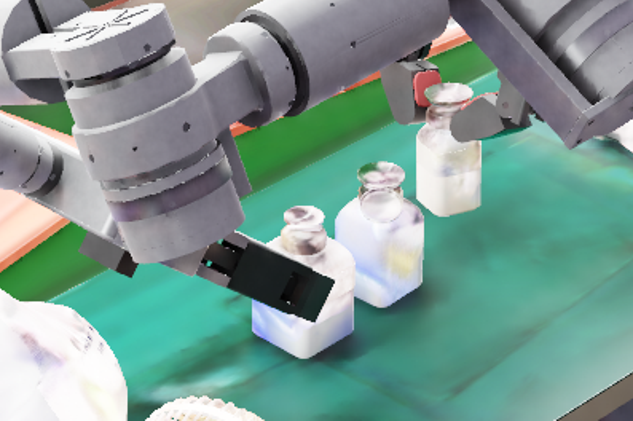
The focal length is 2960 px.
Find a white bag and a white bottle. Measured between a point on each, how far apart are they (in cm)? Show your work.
White bag: pixel (37, 359), depth: about 211.1 cm
White bottle: pixel (452, 166), depth: about 250.6 cm
Difference in the image plane: about 36.1 cm
Depth difference = 250.6 - 211.1 = 39.5 cm
Straight-line distance = sqrt(difference in the image plane^2 + depth difference^2) = sqrt(36.1^2 + 39.5^2) = 53.5 cm
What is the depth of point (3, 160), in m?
2.070
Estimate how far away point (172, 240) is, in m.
1.775
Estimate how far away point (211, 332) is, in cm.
245.5
